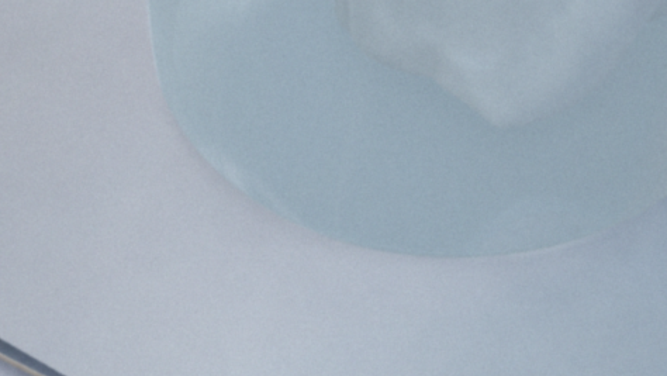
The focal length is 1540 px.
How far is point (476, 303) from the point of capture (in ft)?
1.130

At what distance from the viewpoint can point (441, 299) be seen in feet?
1.132

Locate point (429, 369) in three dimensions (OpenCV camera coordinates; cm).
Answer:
(2.1, 3.9, 33.3)

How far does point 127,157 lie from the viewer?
37.1 centimetres

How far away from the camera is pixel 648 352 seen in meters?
0.336

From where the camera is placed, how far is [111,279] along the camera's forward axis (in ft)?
1.141

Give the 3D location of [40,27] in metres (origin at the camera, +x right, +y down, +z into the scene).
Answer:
(-0.076, -0.042, 0.399)

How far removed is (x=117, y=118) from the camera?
37.9 centimetres

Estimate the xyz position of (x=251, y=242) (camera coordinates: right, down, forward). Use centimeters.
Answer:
(-1.9, 1.3, 35.5)

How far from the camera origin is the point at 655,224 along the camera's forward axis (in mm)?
359

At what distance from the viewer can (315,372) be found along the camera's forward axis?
1.091 feet

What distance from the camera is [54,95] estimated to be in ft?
1.260
